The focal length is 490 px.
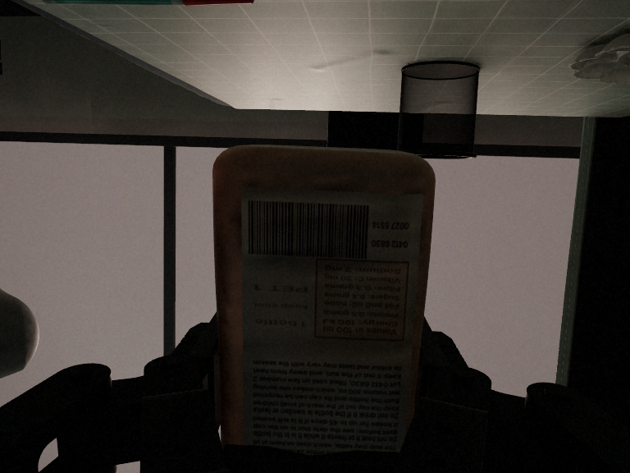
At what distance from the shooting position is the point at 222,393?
121 mm

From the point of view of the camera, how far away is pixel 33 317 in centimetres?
62.9

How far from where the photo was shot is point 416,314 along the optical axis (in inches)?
4.46

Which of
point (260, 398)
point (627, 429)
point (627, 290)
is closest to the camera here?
point (627, 429)

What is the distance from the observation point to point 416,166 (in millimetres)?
106

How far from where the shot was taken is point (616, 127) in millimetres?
905

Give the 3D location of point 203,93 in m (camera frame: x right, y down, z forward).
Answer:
(-0.177, -0.226, 0.774)

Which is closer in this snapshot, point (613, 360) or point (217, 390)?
point (217, 390)

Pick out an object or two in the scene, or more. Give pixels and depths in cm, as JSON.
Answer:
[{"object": "black mesh pen holder", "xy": [431, 118], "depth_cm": 51.0}, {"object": "white flower-shaped paint palette", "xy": [607, 63], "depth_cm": 48.2}]

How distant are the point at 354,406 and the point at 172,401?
46 millimetres

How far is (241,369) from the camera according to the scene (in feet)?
0.378

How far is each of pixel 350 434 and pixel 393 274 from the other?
0.041 m

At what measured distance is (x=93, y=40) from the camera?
1.577ft

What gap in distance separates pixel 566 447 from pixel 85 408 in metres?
0.094

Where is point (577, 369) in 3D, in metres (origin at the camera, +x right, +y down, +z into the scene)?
(0.519, 0.264, 0.971)

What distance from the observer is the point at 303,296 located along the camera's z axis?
110 mm

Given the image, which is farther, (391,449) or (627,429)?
(391,449)

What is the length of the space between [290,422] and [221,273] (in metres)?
0.039
